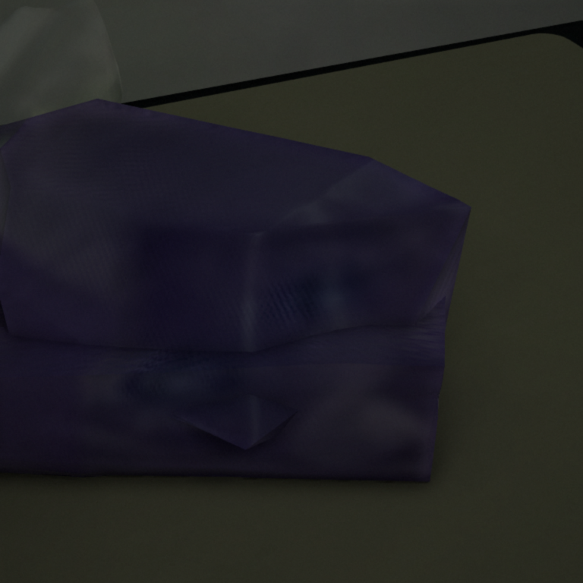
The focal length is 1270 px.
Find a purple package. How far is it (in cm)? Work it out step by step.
Location: (170, 354)
Opposite edges: (231, 476), (236, 128)
Size in pixels = sqrt((236 - 231)^2 + (476 - 128)^2) = 348 px
Physical size ≈ 9.3 cm
Depth = focal length * physical size / size in pixels = 1270 * 9.3 / 348 = 33.9 cm
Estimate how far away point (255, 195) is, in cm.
33.3
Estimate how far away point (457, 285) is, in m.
0.411
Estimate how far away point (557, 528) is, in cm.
32.1
